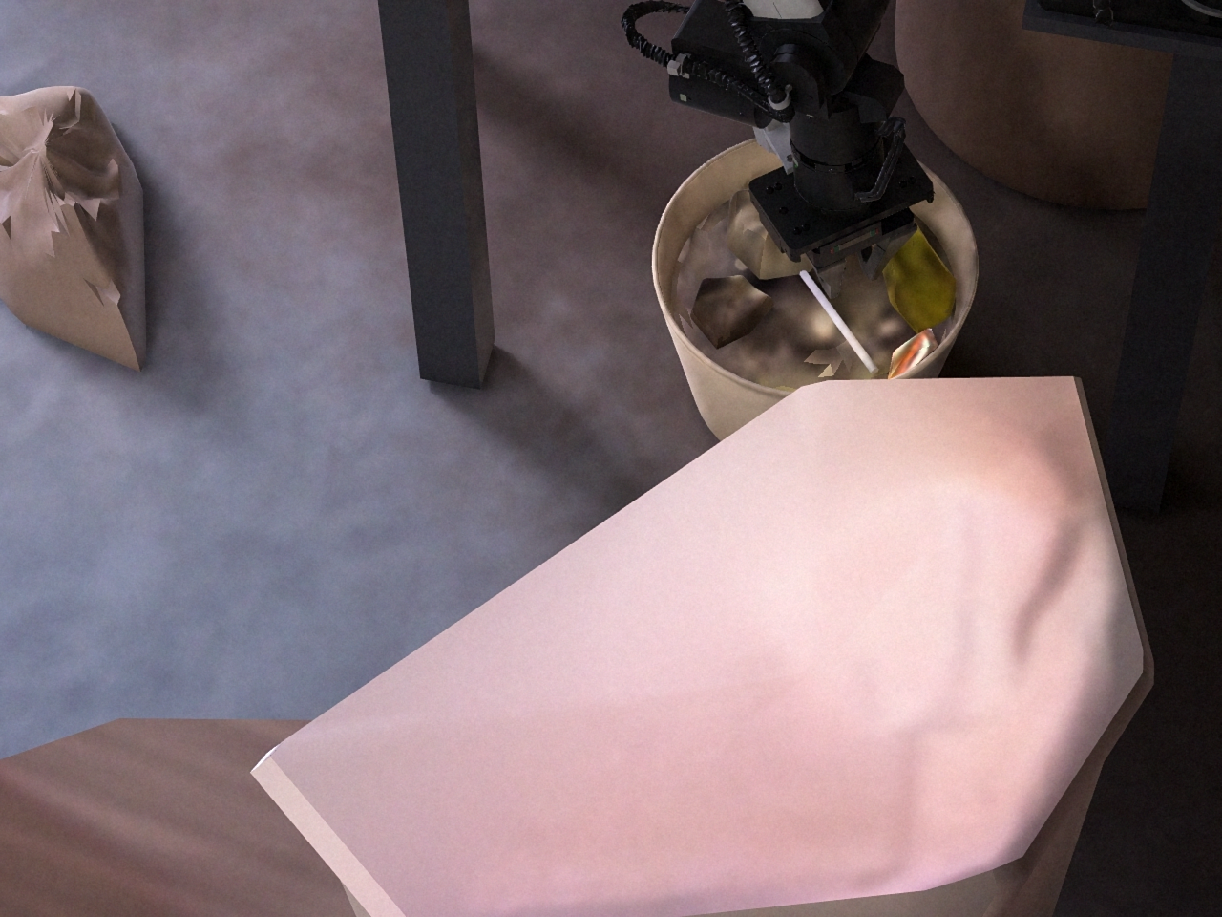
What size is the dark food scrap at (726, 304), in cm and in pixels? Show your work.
Physical size ≈ 4.7 cm
Edges: (703, 334), (747, 280)
Size in pixels = √((747 - 703)² + (334 - 280)²) = 70 px
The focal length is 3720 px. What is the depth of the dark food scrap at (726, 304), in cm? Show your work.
Depth = focal length × physical size / size in pixels = 3720 × 4.7 / 70 = 249.8 cm
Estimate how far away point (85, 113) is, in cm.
258.4
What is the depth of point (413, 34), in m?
2.197
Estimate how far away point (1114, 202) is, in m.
2.584
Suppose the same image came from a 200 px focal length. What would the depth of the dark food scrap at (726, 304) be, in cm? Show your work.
Depth = focal length × physical size / size in pixels = 200 × 4.7 / 70 = 13.4 cm
